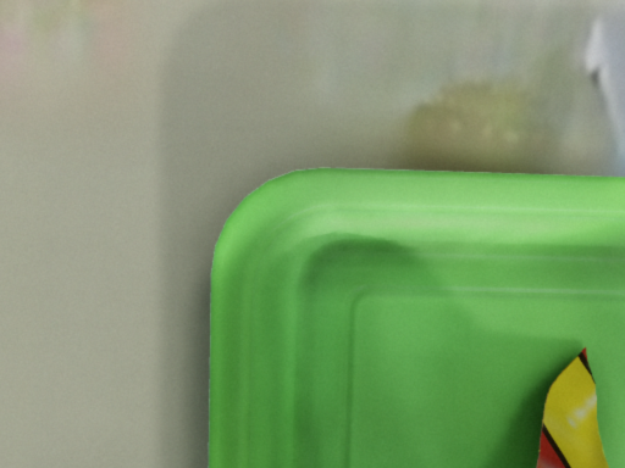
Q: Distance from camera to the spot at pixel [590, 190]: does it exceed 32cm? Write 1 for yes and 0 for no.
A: 0
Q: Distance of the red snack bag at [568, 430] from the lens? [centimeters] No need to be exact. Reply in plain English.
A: I'd estimate 21cm.
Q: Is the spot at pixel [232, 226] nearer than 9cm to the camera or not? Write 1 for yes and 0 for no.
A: 0
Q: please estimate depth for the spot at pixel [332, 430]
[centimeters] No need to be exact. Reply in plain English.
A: Close to 23cm.
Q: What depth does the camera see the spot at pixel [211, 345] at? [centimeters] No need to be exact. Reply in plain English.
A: I'd say 17cm.
